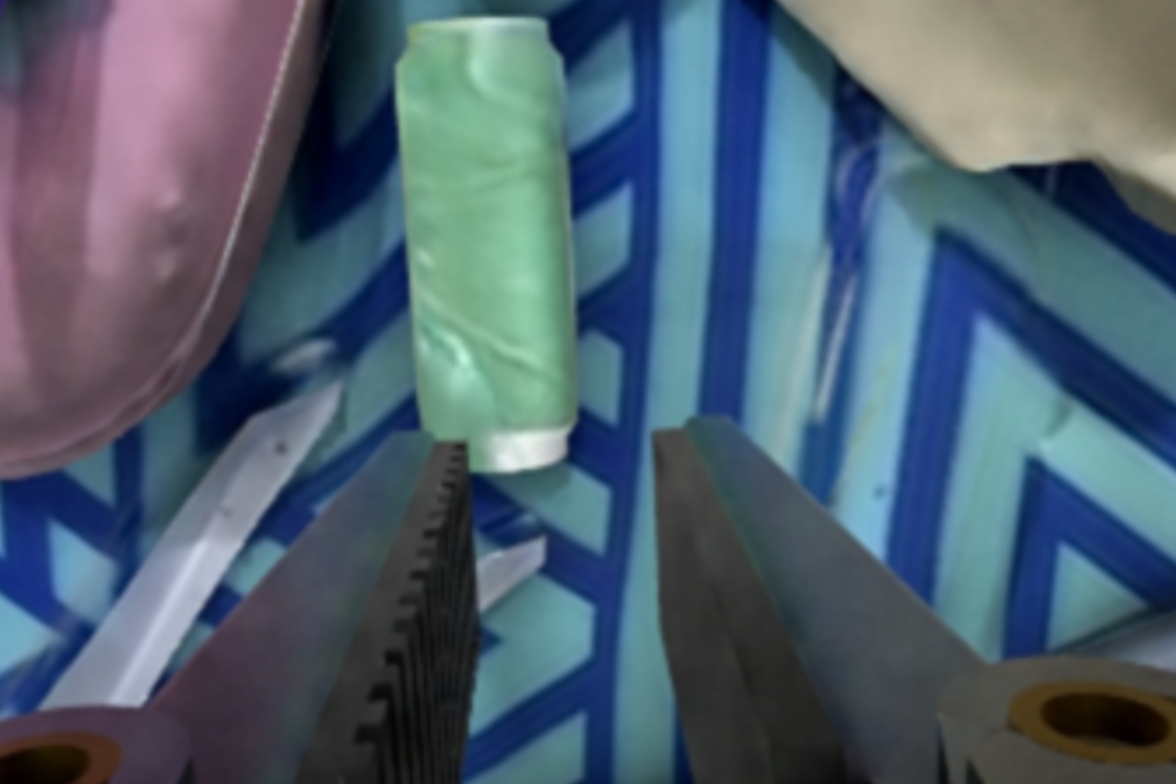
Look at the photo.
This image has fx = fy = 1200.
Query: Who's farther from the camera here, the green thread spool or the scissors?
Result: scissors
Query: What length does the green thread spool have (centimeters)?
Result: 5.6
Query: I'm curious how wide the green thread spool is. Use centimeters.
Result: 2.1
